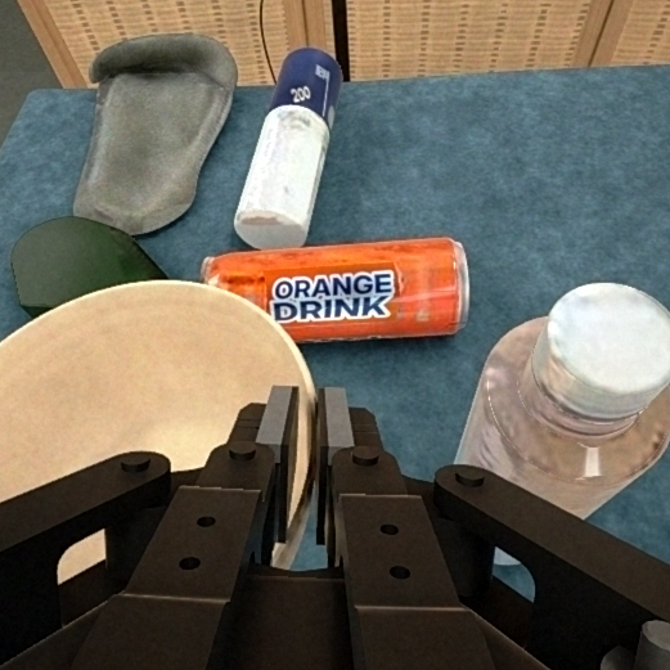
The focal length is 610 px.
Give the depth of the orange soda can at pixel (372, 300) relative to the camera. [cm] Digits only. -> 33.1
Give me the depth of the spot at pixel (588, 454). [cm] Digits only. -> 17.6
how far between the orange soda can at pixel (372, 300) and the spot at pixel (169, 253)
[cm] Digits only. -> 16.6
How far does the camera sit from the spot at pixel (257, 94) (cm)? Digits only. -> 49.1
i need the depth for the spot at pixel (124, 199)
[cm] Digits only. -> 43.0
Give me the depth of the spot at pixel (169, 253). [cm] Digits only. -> 41.9
